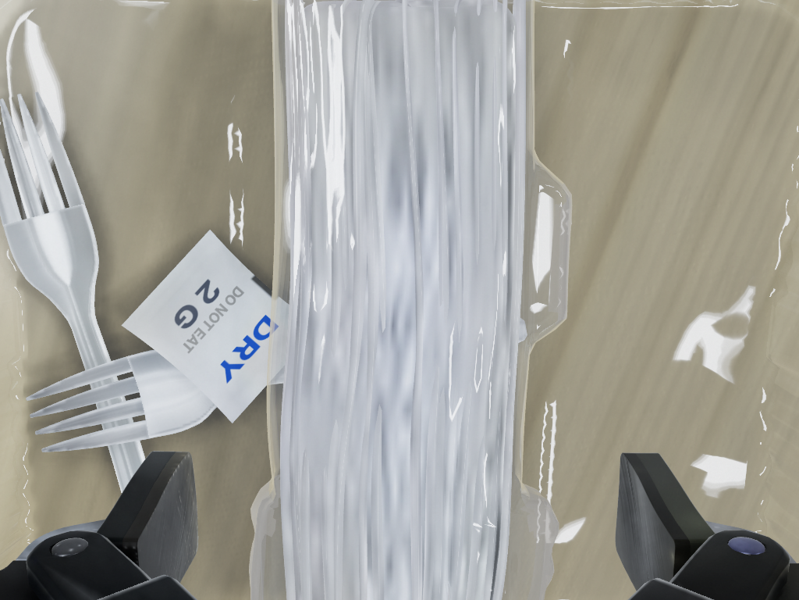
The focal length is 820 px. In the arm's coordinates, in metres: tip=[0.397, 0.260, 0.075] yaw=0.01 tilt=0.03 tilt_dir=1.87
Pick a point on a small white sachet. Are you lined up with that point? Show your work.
Small white sachet: at (221, 334)
Spot straight below the gripper: (405, 406)
Error right in the picture ≈ -0.056 m
Error up in the picture ≈ 0.013 m
Picture right, in the arm's axes = (cos(yaw), sin(yaw)) = (cos(0.01), sin(0.01)) = (1.000, 0.010)
Picture up, in the arm's axes = (-sin(yaw), cos(yaw)) = (-0.010, 1.000)
Move = error right × picture right + error up × picture up = -0.056 × (1.000, 0.010) + 0.013 × (-0.010, 1.000) = (-0.056, 0.012) m
Goal = tip + move = (0.397, 0.260) + (-0.056, 0.012) = (0.341, 0.272) m
Distance to move = √((-0.056)² + 0.012²) = 0.057 m
Lined up (within 0.02 m)? 0.057 ≥ 0.02, so no
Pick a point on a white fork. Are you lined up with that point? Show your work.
White fork: at (40, 251)
Spot straight below the gripper: (405, 406)
Error right in the picture ≈ -0.113 m
Error up in the picture ≈ 0.037 m
Picture right, in the arm's axes = (cos(yaw), sin(yaw)) = (cos(0.01), sin(0.01)) = (1.000, 0.010)
Picture up, in the arm's axes = (-sin(yaw), cos(yaw)) = (-0.010, 1.000)
Move = error right × picture right + error up × picture up = -0.113 × (1.000, 0.010) + 0.037 × (-0.010, 1.000) = (-0.113, 0.036) m
Goal = tip + move = (0.397, 0.260) + (-0.113, 0.036) = (0.284, 0.296) m
Distance to move = √((-0.113)² + 0.036²) = 0.119 m
Lined up (within 0.02 m)? 0.119 ≥ 0.02, so no
